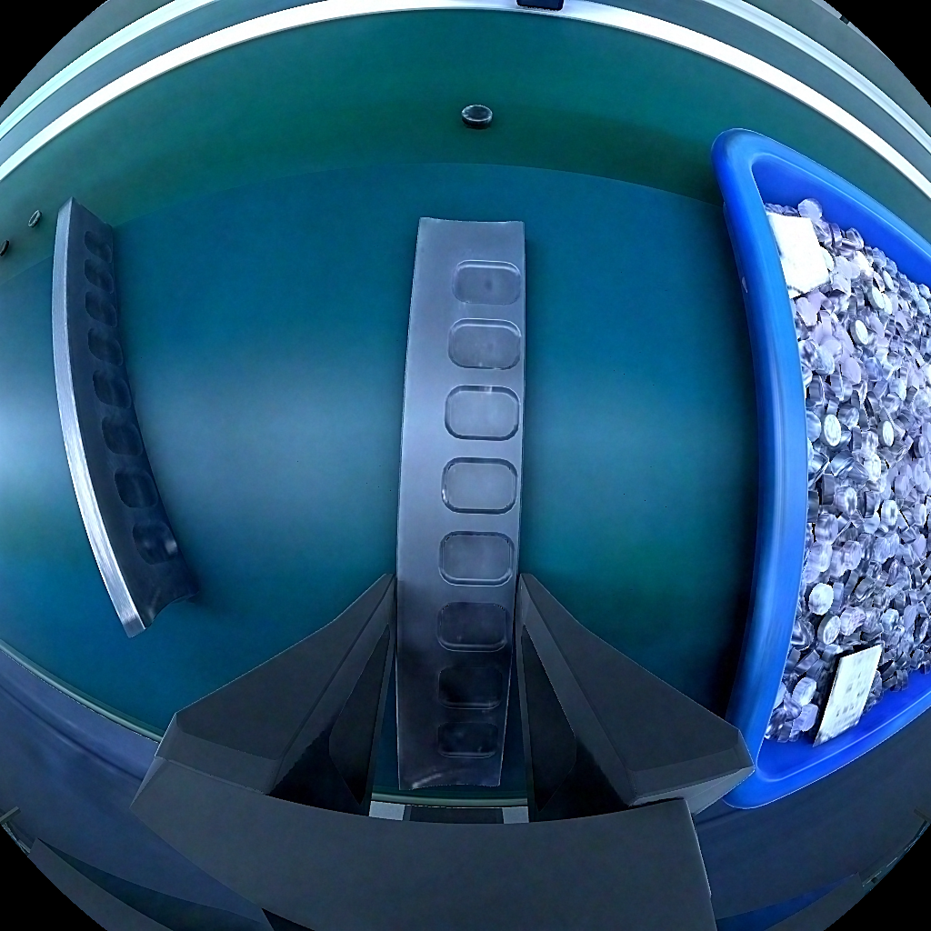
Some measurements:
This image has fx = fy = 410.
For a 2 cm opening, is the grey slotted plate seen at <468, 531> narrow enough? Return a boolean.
false
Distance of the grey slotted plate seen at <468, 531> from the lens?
roughly 10.8 cm
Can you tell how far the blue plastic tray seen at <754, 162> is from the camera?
roughly 9.6 cm
